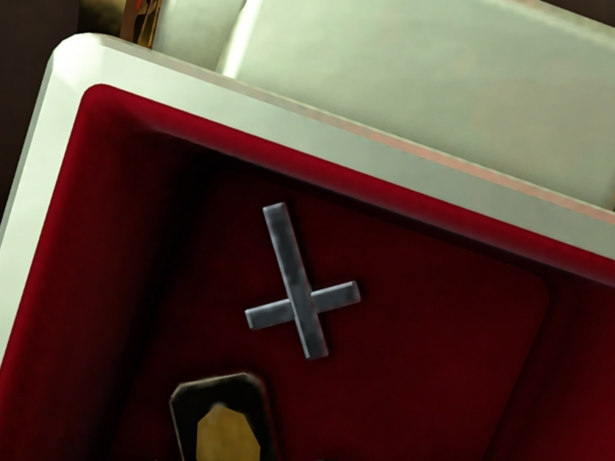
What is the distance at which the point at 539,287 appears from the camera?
0.095 metres

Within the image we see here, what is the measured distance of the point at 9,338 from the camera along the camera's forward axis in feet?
0.182

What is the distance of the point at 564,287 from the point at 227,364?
42 mm

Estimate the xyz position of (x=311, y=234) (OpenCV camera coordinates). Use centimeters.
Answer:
(0.0, 0.0, 9.2)

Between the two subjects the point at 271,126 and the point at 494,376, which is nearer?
the point at 271,126

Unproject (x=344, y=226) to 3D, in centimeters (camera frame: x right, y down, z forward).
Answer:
(0.4, 0.0, 9.2)

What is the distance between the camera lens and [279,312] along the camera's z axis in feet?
0.300

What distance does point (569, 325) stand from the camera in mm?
93

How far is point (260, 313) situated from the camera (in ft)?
0.300

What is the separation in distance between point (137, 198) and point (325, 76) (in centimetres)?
2.8

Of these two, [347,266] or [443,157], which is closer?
[443,157]

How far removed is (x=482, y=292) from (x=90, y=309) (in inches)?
1.92

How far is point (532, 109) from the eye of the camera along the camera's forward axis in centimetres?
8.7

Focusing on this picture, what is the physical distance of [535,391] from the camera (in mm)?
95

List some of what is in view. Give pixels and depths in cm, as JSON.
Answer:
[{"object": "small cross pendant", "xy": [298, 296], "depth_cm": 9.1}]

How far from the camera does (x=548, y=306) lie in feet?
0.312

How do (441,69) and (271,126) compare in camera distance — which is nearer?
(271,126)

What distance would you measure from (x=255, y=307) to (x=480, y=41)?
40 mm
